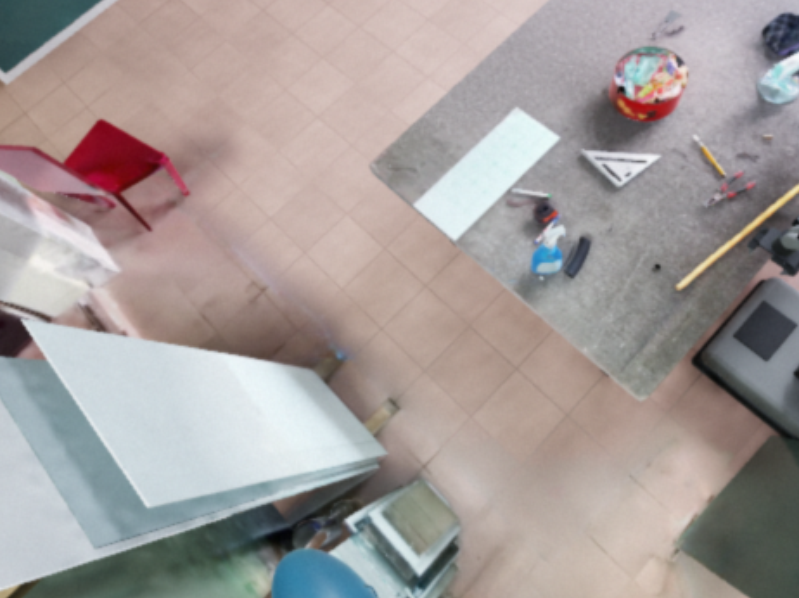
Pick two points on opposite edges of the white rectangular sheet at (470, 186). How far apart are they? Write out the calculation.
True size ≈ 51.3 cm
Edges: (433, 222), (538, 122)
Size in the image = √((538 - 433)² + (222 - 122)²) = 145 px
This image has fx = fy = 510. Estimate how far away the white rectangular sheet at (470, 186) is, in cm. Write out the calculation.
Depth = focal length × true size / size in the image = 510 × 51.3 / 145 = 180.4 cm
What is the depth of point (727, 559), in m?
1.711
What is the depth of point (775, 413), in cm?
192.4
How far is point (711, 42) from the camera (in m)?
1.818
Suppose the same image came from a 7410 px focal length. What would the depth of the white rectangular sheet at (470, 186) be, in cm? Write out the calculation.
Depth = focal length × true size / size in the image = 7410 × 51.3 / 145 = 2621.6 cm
